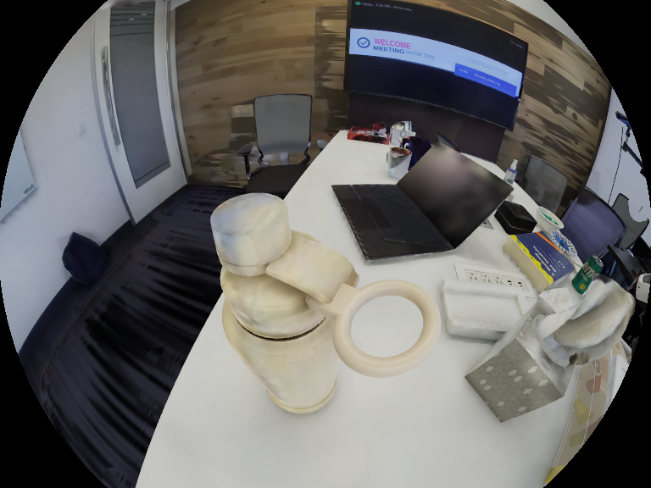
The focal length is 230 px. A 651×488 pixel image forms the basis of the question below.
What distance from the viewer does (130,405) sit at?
2.035 feet

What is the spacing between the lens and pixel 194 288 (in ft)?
4.17

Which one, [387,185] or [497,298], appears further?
[387,185]

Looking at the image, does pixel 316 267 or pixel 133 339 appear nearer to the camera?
pixel 316 267

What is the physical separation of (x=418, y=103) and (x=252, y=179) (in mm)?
1243

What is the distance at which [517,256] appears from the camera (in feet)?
1.49

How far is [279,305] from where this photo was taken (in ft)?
0.32

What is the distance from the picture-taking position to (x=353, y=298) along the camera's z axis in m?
0.10

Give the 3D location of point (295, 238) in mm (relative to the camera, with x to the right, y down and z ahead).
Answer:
(-16, -3, 119)

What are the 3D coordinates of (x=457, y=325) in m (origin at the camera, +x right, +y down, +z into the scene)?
(0.214, 0.133, 0.306)

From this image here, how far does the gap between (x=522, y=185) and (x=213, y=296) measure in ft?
8.49

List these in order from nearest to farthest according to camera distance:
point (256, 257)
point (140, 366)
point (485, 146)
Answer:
point (256, 257) → point (140, 366) → point (485, 146)

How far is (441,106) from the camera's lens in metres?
1.15

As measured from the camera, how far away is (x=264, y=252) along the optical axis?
0.10m

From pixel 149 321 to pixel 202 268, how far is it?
0.53m

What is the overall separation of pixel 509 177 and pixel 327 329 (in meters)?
1.09

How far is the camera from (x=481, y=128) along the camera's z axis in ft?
3.94
